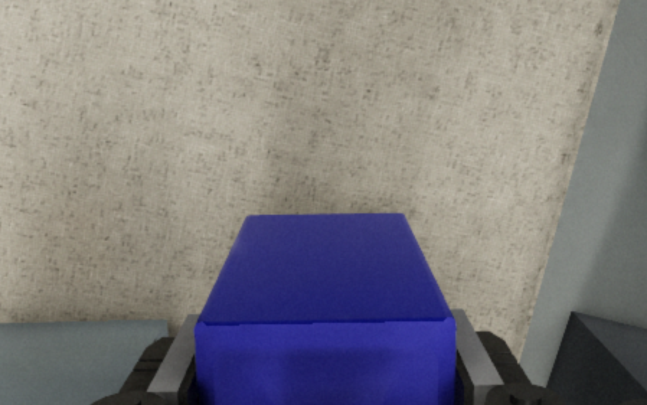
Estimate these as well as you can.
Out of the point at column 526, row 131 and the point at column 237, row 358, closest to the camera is the point at column 237, row 358.
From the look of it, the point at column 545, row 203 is 219 mm from the camera.
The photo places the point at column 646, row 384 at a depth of 750 mm.
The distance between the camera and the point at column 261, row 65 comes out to 211 mm.
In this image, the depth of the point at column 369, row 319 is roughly 117 mm.
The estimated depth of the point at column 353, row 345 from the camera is 115 mm.
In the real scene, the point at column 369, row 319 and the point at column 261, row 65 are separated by 115 mm, point to point.
